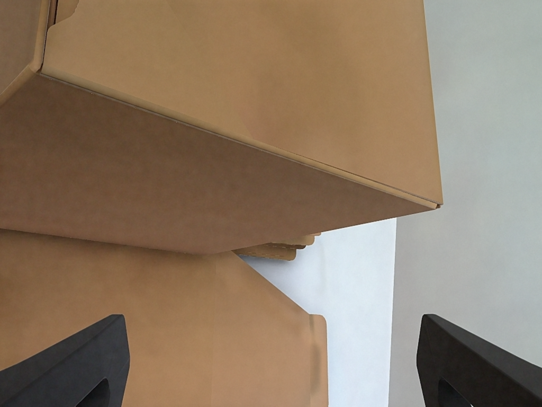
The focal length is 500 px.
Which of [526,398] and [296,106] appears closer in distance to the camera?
[526,398]

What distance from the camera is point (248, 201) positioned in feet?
0.608

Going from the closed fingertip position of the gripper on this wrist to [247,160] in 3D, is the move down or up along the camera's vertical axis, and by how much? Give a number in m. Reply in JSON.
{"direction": "up", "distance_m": 0.043}

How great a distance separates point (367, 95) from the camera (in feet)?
0.571

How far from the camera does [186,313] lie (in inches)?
11.37

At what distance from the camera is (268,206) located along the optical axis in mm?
192

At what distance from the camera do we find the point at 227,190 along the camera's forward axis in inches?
6.75

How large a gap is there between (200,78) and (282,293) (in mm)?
237

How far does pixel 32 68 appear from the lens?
96mm

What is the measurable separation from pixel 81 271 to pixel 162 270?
46 mm

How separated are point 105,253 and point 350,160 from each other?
157 millimetres

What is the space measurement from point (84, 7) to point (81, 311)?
180 millimetres

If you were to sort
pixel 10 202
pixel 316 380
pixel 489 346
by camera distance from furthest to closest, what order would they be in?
pixel 316 380 > pixel 10 202 > pixel 489 346

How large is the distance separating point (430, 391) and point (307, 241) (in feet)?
0.832

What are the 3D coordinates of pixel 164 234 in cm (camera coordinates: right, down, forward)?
(-5.1, 1.5, 24.2)

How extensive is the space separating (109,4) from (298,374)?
28.0cm

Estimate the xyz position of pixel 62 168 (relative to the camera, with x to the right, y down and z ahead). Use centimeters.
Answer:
(-6.1, -1.0, 14.9)

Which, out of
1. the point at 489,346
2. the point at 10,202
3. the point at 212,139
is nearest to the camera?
the point at 489,346

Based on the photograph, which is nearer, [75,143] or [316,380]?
[75,143]

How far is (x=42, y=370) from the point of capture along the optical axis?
0.256 feet

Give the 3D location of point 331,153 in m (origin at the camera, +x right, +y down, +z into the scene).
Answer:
(0.018, -0.015, 0.154)

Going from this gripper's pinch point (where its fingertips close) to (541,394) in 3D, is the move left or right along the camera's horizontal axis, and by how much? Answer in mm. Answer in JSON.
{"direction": "right", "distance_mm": 36}

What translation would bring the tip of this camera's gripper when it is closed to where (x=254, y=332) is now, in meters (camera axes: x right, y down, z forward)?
(-0.011, 0.050, 0.202)

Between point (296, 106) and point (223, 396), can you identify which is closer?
point (296, 106)

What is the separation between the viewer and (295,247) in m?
0.367

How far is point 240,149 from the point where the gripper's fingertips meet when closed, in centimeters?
5.0

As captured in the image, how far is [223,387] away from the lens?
0.296 meters
